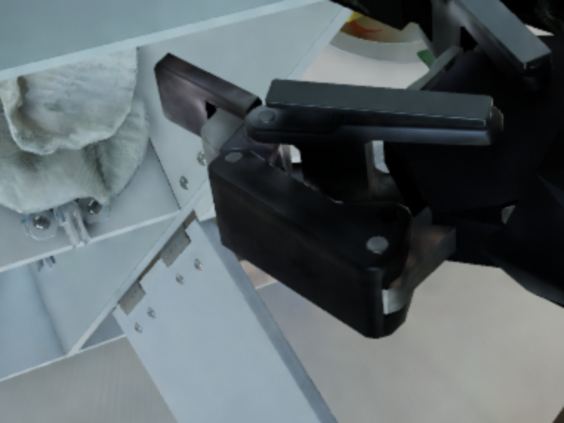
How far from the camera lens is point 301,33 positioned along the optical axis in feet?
1.928

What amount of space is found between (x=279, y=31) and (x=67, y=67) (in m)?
0.151

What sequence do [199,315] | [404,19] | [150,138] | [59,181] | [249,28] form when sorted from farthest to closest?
[199,315], [150,138], [59,181], [249,28], [404,19]

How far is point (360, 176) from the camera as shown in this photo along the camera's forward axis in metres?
0.370

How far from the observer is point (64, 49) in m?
0.484

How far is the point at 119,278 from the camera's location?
863 mm

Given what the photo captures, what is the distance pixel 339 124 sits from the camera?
358 mm

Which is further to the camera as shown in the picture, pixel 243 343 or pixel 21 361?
pixel 21 361

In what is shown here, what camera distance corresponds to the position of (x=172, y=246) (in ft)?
2.609

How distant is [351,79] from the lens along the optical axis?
2.351 ft

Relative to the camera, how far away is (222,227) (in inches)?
14.37

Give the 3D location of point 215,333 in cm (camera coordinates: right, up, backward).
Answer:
(-3.9, -7.1, -80.1)

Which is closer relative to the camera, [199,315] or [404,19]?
[404,19]

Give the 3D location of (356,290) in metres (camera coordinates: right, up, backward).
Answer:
(0.018, -0.019, -0.333)

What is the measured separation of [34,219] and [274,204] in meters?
0.392

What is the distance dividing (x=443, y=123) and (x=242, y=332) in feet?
1.423

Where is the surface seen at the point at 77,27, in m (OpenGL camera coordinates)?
(-0.073, 0.066, -0.490)

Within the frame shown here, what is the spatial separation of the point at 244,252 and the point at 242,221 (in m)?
0.012

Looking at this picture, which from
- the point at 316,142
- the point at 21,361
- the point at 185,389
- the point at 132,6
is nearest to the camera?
the point at 316,142

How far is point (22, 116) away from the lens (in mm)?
721

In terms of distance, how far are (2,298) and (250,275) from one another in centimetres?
19.4

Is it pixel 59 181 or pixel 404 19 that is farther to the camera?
pixel 59 181

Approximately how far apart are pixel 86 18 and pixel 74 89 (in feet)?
0.751
